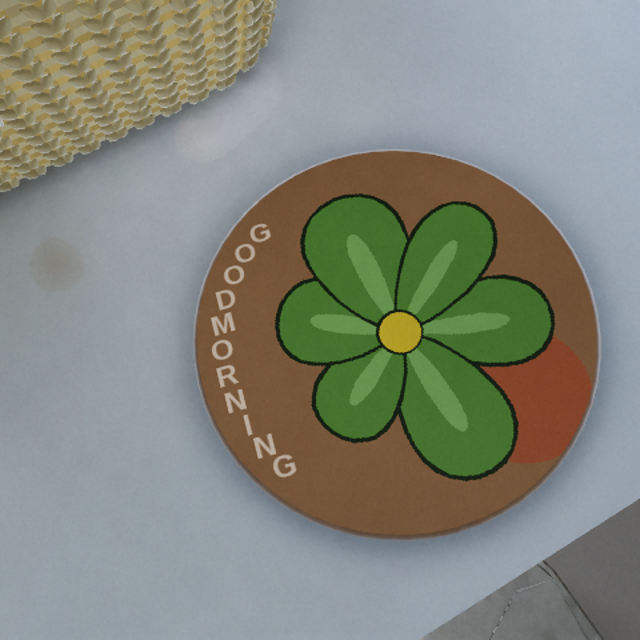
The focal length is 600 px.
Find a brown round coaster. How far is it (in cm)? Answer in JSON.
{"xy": [400, 322], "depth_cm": 14.6}
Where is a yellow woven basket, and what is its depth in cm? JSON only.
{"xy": [56, 91], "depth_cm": 14.2}
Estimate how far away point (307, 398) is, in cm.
14.4
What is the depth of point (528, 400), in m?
0.138
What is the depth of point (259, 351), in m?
0.148
